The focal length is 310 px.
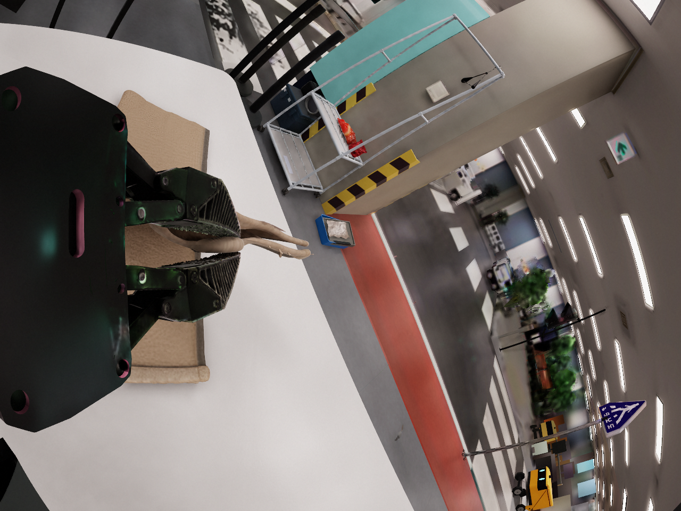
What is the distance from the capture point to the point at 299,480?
34.5cm

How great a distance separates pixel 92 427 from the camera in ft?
0.63

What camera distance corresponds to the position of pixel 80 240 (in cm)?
5.7

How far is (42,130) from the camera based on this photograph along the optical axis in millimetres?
40

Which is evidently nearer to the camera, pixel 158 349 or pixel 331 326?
pixel 158 349

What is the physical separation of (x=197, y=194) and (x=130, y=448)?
0.27 meters

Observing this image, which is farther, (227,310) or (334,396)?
(334,396)

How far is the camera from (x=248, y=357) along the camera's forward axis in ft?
1.25

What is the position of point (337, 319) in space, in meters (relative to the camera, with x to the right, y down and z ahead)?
(-0.018, 0.404, 1.909)

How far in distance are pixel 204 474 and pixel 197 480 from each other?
12mm

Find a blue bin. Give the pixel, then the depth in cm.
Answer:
[331,228], 213.7 cm

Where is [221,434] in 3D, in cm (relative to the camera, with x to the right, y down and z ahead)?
(-13.9, 20.9, 29.9)

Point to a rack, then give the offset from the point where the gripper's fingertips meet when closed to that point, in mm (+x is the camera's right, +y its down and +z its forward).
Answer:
[292,163], offset (-262, -638, 1863)

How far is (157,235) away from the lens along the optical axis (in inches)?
12.89

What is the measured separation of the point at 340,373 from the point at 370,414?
149.7cm

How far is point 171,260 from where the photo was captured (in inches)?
13.09

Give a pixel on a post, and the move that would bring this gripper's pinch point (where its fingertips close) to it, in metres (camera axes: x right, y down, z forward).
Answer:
(300, 67), offset (-0.188, -1.218, 1.536)

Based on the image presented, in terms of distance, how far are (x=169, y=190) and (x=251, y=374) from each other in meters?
0.32

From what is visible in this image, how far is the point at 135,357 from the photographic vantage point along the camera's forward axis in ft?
0.82
